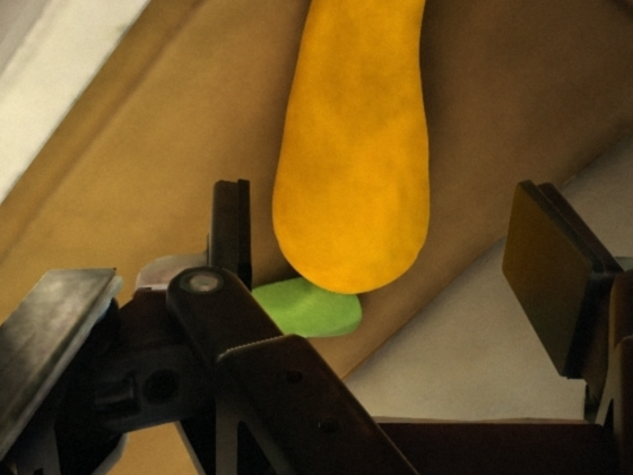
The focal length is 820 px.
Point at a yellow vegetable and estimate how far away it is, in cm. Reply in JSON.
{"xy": [373, 158], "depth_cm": 19.6}
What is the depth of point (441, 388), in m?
0.255
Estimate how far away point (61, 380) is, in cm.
10.6
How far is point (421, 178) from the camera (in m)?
0.204
